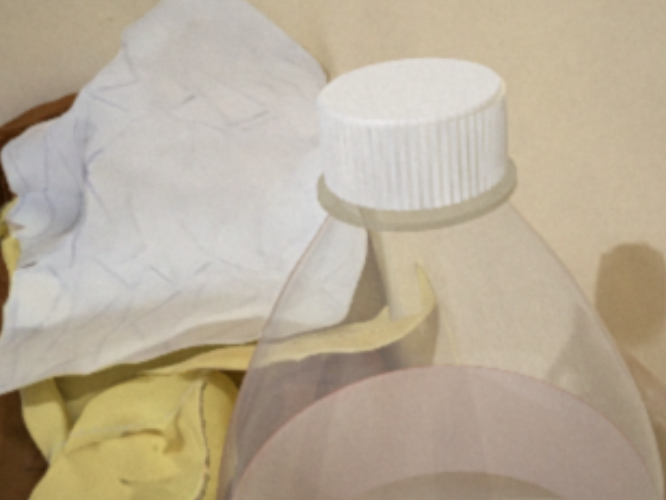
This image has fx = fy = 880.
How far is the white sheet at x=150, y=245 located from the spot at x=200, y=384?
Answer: 139 mm
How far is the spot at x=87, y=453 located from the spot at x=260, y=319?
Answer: 133 mm
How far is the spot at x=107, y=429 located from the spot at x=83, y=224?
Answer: 148 mm
